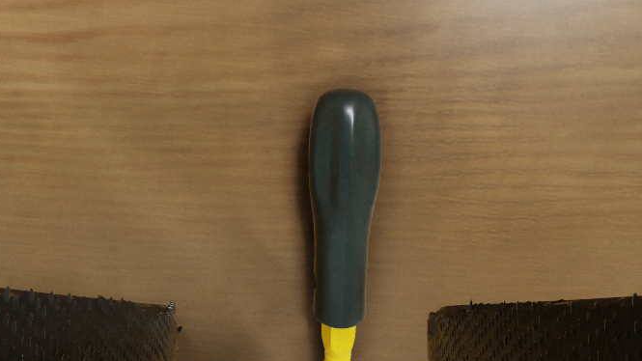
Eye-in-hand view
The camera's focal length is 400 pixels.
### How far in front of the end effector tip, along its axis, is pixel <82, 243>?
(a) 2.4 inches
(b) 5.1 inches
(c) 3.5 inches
a

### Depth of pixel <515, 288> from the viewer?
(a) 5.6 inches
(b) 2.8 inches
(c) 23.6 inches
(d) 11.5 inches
a

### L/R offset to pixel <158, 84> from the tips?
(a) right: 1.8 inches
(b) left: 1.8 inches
b

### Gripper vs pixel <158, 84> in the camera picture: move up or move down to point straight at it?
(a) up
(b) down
a

